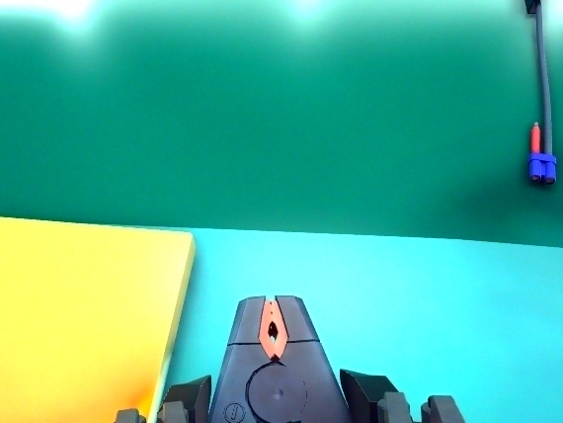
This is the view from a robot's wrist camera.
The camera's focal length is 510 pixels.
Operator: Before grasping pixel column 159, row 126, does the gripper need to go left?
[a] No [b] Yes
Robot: [b]
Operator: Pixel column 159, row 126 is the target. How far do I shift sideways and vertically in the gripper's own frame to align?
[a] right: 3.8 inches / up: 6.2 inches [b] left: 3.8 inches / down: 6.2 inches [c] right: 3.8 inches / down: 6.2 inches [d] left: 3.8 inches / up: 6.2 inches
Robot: [d]
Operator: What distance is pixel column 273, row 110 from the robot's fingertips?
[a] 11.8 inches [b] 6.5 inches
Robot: [a]
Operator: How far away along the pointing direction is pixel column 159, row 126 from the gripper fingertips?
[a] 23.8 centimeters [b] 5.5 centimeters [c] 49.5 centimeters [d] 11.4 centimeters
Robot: [a]
